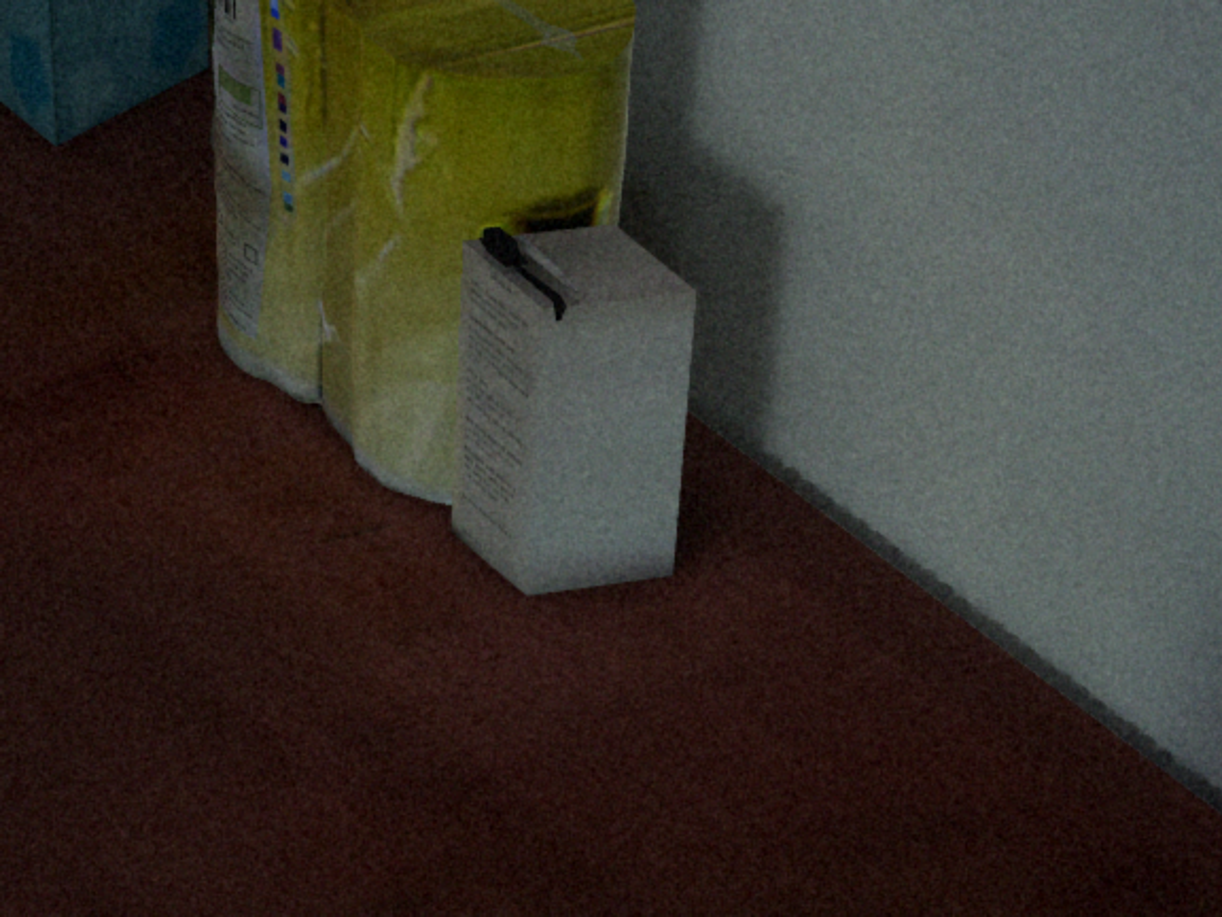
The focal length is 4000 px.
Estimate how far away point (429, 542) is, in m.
1.722
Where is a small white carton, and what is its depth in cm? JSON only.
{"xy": [580, 514], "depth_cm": 167.9}
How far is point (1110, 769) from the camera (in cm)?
162.8
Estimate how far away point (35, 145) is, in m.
1.968
